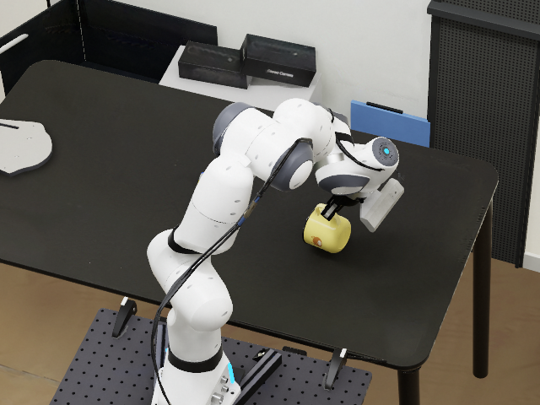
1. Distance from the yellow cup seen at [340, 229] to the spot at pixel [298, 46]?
0.91 m
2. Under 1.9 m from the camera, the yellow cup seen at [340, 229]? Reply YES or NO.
NO
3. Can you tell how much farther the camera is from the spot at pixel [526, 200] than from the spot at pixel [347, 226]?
0.84 m
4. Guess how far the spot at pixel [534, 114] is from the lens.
4.74 m
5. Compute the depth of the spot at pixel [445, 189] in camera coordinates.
4.33 m
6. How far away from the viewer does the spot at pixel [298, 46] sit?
4.89 m
